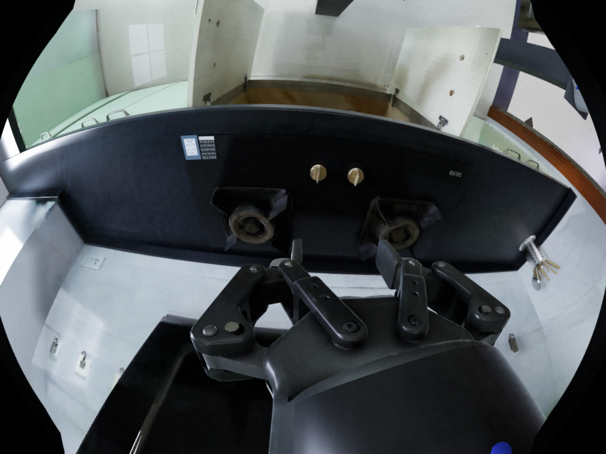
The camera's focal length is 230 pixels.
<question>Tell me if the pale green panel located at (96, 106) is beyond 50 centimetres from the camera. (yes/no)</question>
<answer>yes</answer>
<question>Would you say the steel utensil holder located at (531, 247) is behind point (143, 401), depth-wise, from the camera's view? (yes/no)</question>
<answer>yes</answer>
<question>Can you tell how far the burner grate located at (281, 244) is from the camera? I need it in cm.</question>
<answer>68.6 centimetres</answer>
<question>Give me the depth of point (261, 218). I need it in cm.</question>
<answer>59.3 centimetres</answer>
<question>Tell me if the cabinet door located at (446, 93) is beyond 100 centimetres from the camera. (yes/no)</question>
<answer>no</answer>
